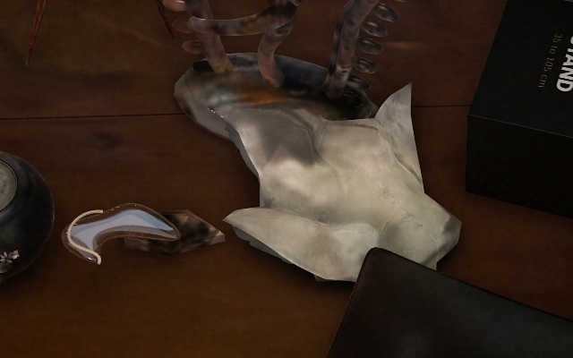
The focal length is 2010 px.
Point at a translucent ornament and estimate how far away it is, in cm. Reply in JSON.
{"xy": [173, 234], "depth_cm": 98.8}
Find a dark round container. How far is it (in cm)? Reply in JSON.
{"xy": [38, 209], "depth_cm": 97.0}
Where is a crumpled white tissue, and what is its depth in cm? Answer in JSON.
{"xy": [356, 168], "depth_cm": 99.3}
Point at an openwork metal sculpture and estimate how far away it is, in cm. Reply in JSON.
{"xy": [311, 91], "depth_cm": 103.1}
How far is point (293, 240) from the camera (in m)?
0.972
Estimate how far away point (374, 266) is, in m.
0.955
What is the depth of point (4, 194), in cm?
96.7
